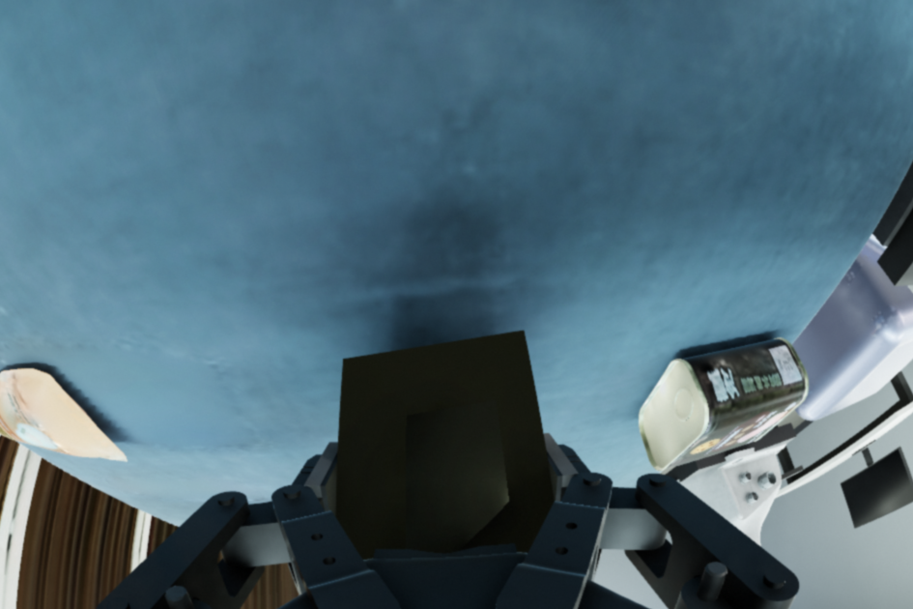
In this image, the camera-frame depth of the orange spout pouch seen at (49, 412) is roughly 17.4 cm.
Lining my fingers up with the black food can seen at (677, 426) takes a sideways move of 15.4 cm to the right.
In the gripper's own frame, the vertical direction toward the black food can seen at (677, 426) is down.
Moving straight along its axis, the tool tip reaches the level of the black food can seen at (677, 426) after 7.7 cm.
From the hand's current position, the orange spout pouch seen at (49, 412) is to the left.
